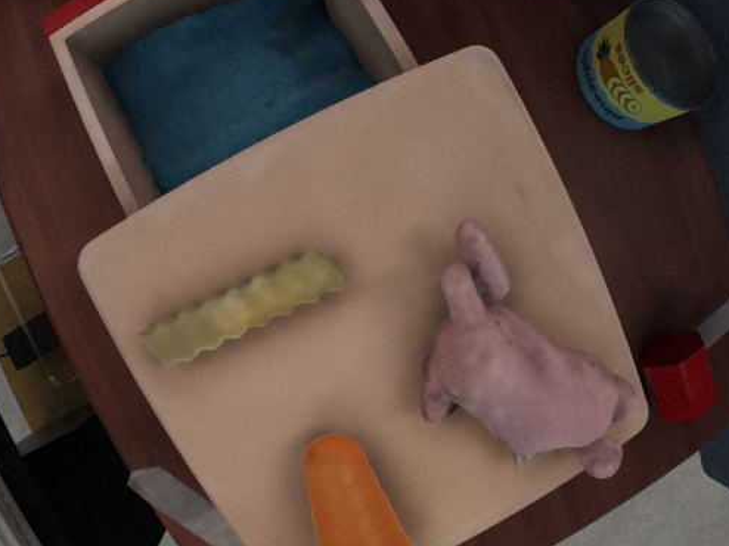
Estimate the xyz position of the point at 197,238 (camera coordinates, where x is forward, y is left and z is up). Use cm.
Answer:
(15.0, 5.0, 1.1)

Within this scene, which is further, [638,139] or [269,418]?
[638,139]

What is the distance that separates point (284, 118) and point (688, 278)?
0.257m

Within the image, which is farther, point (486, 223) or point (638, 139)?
point (638, 139)

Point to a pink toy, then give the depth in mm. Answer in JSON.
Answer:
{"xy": [540, 382], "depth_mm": 128}

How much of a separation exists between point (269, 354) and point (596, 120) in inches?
9.13

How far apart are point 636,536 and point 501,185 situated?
1272 mm

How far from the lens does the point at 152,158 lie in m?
0.202

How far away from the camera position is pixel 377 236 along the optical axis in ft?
0.510

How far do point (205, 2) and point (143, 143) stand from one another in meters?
0.067

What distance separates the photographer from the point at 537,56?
0.873ft

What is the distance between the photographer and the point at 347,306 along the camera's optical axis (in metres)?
0.155

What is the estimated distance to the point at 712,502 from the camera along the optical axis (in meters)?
1.059

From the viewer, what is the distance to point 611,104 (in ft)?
0.823

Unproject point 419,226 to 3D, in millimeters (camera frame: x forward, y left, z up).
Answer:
(157, -17, 14)

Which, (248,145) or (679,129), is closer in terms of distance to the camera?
(248,145)

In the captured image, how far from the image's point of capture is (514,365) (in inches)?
5.07

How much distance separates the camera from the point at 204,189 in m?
0.150

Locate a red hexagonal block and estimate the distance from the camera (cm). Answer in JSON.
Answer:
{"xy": [669, 354], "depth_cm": 25.4}
